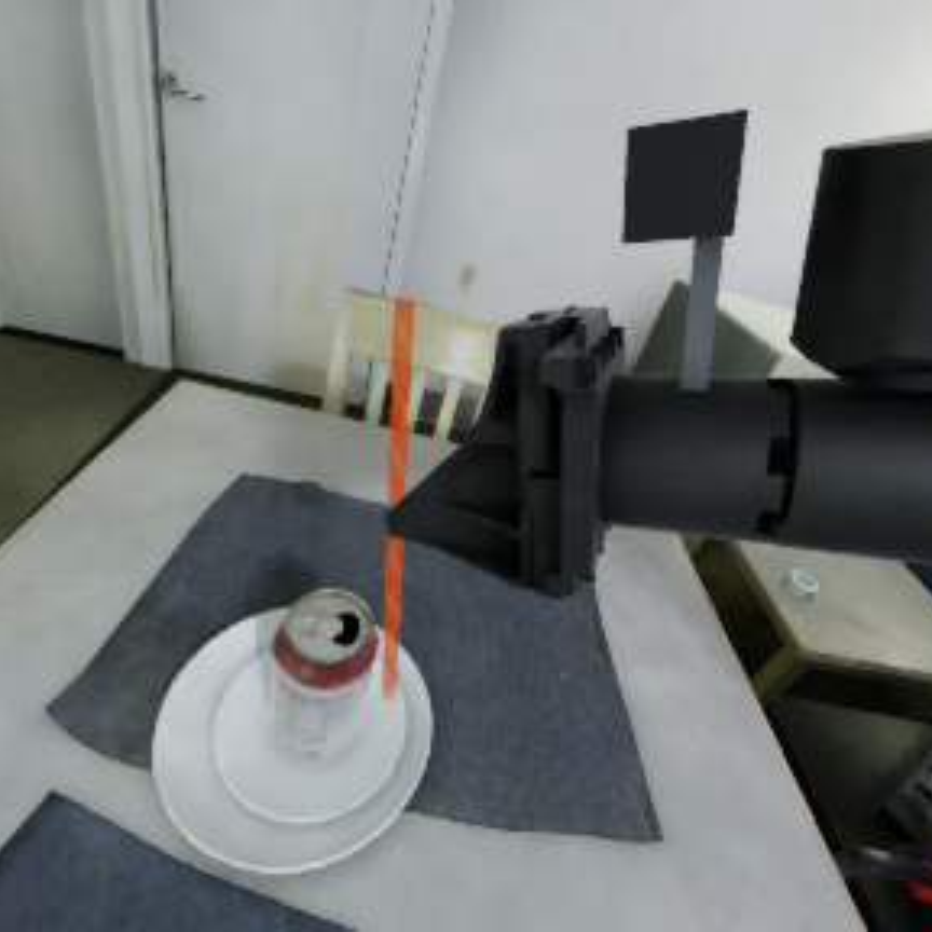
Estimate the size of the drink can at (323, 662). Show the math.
Physical span ≈ 12.2 cm
Edge pixels: (319, 759), (327, 589)
Apparent span = √((327 - 319)² + (759 - 589)²) = 170 px
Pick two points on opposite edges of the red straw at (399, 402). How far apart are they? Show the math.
Physical span ≈ 9.3 cm
Edge pixels: (395, 504), (404, 298)
Apparent span = √((404 - 395)² + (504 - 298)²) = 206 px
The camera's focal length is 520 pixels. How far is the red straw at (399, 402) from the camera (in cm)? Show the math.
Distance = focal length × physical span / apparent span = 520 × 9.3 / 206 = 23.5 cm
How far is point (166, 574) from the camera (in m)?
0.483
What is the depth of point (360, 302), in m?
0.841
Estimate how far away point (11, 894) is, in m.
0.292
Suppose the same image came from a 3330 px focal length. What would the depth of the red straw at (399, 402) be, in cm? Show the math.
Distance = focal length × physical span / apparent span = 3330 × 9.3 / 206 = 150.3 cm
